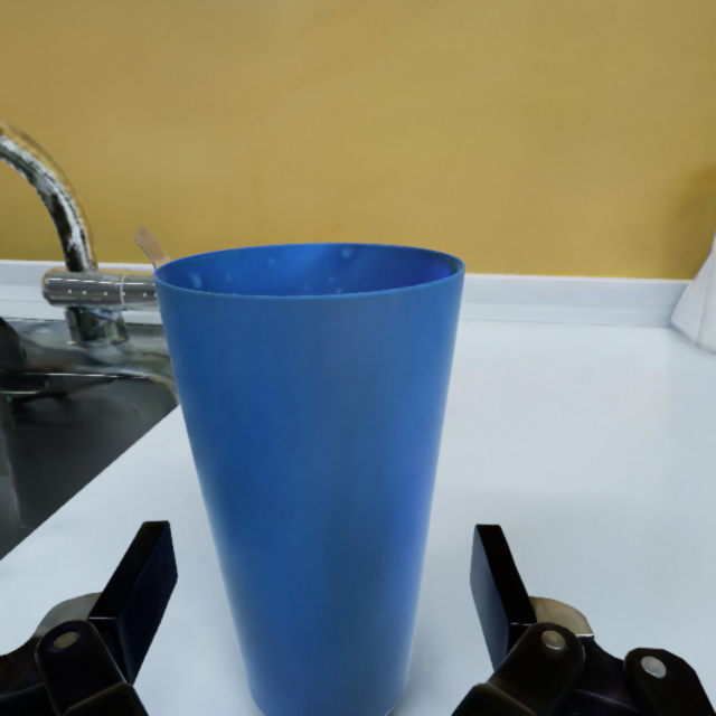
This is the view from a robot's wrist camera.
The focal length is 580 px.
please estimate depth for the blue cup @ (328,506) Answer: 14.8 cm.
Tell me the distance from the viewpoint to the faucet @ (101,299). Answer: 59.8 cm.
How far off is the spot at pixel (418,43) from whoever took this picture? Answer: 60.8 cm.
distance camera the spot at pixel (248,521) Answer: 15.4 cm.
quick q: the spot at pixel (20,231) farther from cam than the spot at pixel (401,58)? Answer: Yes.
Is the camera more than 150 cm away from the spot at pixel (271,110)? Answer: No.
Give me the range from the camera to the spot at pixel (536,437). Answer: 38.6 cm.
